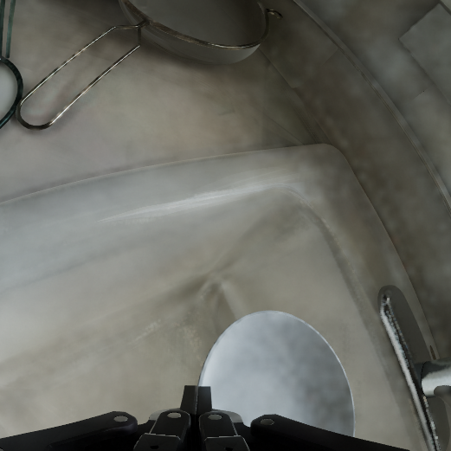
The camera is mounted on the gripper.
Work out where to send the fingers, relative to themselves, to reach the tap spout at (446, 392). In centimeters, please. Right: 25.7 centimetres, down: 6.5 centimetres, forward: 9.3 centimetres.
Fingertips: closer than 50 centimetres to the round kitchen utensil at (192, 32)? Yep.
